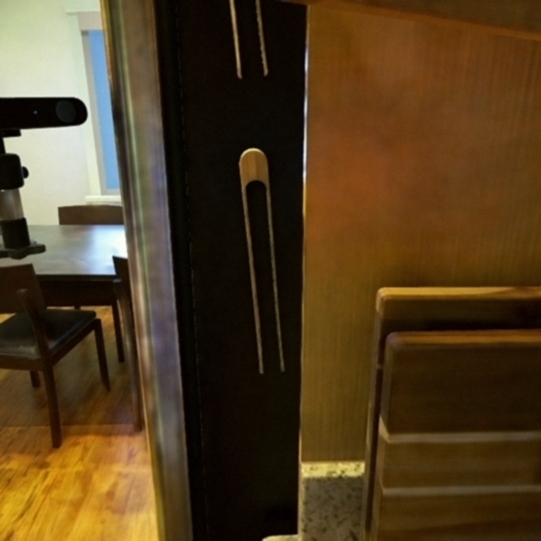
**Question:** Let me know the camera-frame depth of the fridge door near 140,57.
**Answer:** 39.7 cm

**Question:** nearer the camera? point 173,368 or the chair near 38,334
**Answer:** Point 173,368

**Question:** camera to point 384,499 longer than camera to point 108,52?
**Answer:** Nope

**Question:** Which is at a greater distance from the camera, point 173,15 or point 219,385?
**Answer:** Point 219,385

